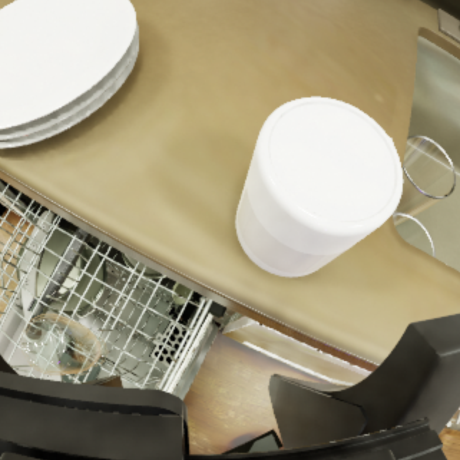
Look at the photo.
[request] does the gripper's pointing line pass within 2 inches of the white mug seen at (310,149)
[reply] No.
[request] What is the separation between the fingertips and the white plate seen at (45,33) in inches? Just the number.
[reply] 13.3
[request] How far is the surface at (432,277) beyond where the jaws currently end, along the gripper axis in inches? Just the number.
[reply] 3.1
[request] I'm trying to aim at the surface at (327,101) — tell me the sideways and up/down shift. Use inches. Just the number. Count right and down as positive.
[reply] [2.9, -5.0]
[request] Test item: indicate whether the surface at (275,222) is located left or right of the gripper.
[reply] right
